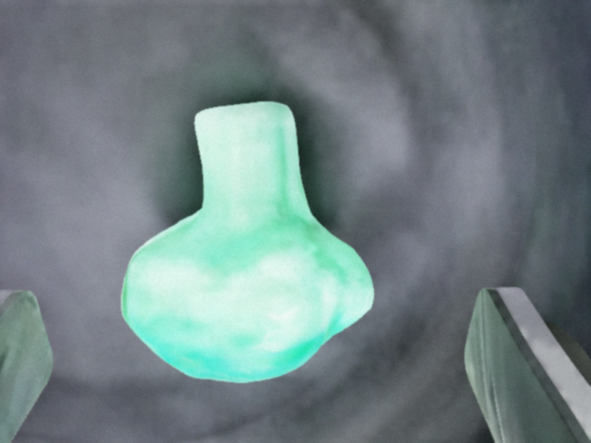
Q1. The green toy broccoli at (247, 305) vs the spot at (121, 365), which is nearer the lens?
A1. the green toy broccoli at (247, 305)

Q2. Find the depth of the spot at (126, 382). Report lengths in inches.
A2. 6.0 inches

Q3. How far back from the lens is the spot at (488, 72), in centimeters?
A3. 11.4 centimeters

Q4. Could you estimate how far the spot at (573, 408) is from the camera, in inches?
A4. 2.5 inches

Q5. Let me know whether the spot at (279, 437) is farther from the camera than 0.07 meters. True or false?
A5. true

